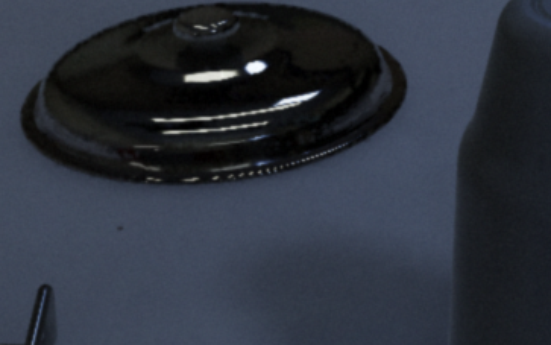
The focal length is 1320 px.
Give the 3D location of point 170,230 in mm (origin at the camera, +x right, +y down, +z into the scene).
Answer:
(-21, 12, 268)

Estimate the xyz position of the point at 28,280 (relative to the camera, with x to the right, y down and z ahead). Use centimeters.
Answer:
(-4.8, 2.1, 25.5)

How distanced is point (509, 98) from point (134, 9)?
0.23 m

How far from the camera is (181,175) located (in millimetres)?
286

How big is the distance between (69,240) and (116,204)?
1.6 cm

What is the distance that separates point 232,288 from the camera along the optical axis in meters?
0.25

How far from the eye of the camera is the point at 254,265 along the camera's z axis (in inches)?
10.01

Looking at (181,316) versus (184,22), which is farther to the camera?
(184,22)

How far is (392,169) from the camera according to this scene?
28.5 centimetres

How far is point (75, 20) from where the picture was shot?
379mm

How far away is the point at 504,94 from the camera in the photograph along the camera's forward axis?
6.54 inches

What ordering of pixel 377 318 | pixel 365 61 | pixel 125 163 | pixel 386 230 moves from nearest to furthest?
pixel 377 318
pixel 386 230
pixel 125 163
pixel 365 61

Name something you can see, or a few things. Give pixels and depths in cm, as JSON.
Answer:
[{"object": "silver lid", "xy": [163, 72], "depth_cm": 30.6}]

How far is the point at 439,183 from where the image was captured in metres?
0.28

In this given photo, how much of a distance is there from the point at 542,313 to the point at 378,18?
0.666ft

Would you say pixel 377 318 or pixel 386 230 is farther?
pixel 386 230

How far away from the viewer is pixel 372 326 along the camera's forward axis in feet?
0.77

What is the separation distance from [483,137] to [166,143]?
12.7cm
